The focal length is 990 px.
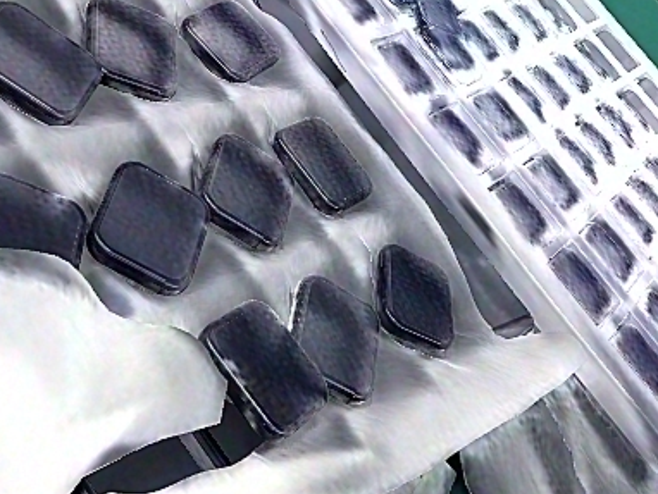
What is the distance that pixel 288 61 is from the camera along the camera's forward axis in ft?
1.561

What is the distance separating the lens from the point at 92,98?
1.230ft

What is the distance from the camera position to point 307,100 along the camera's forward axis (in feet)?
1.530

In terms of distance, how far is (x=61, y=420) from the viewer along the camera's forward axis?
0.843 feet

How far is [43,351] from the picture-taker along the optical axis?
0.254 meters

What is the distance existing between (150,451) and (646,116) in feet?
1.927

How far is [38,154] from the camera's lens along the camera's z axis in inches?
12.97

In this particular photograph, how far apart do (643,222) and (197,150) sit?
0.382m

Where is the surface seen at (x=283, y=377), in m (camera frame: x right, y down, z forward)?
(-0.015, 0.044, 0.340)

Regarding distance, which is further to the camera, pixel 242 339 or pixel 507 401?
pixel 507 401

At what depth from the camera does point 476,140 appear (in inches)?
23.10

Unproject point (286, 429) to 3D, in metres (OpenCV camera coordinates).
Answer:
(-0.014, 0.059, 0.328)

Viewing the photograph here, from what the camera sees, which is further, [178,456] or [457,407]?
[457,407]

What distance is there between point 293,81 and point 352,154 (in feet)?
0.157

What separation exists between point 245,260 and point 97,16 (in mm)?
116

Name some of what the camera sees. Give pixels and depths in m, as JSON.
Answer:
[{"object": "black case", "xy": [269, 398], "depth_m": 0.330}]

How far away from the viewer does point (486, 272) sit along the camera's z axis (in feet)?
1.547
